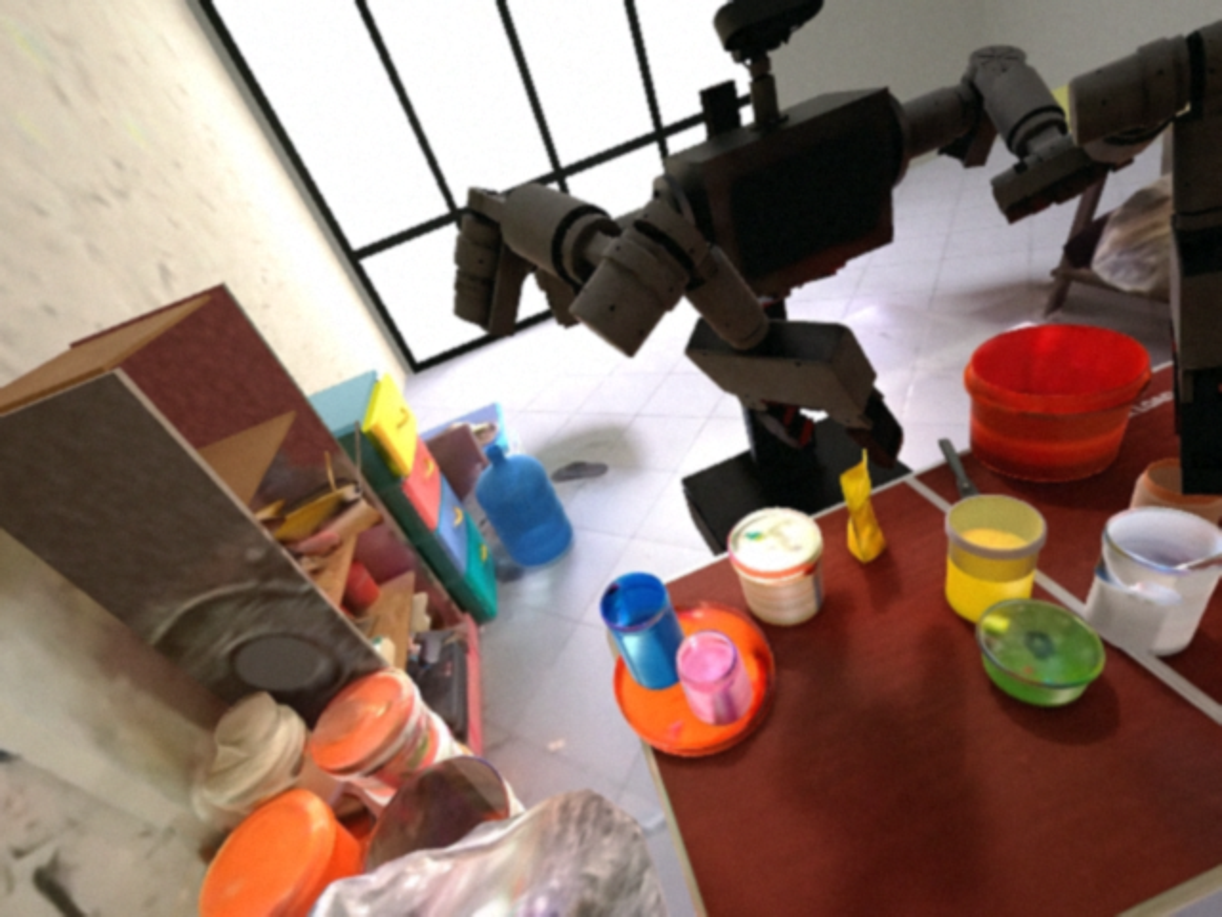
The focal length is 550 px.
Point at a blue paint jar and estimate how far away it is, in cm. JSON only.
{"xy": [650, 652], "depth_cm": 76.2}
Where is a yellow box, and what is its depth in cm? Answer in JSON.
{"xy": [384, 409], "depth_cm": 164.4}
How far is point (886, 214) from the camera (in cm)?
94.9
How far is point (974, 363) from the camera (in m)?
0.959
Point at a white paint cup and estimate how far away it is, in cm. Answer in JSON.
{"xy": [1129, 562], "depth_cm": 60.7}
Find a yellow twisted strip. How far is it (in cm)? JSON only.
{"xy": [860, 516], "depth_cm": 83.7}
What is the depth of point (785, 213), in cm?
90.0
